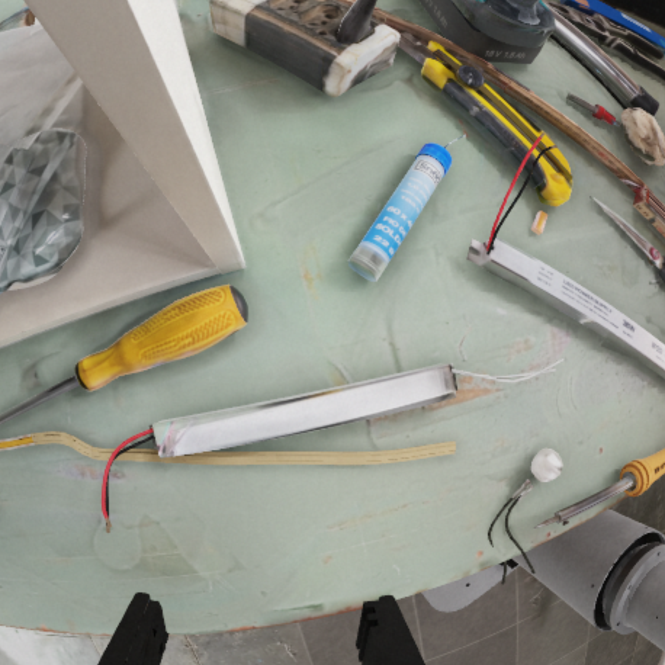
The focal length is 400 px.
jaws-to-silver power supply seen at x=352, y=405 translation (cm)	right by 4.5, up by 1.0, forward by 14.2
jaws-to-solder wire tube seen at x=388, y=237 translation (cm)	right by 6.8, up by 10.4, forward by 16.0
jaws-to-power strip seen at x=251, y=16 translation (cm)	left by 1.4, up by 26.8, forward by 17.5
jaws-to-point x=572, y=137 translation (cm)	right by 25.0, up by 21.2, forward by 19.2
jaws-to-yellow screwdriver seen at x=145, y=349 translation (cm)	left by 6.9, up by 4.1, forward by 14.3
jaws-to-point x=161, y=323 translation (cm)	left by 5.9, up by 5.5, forward by 14.4
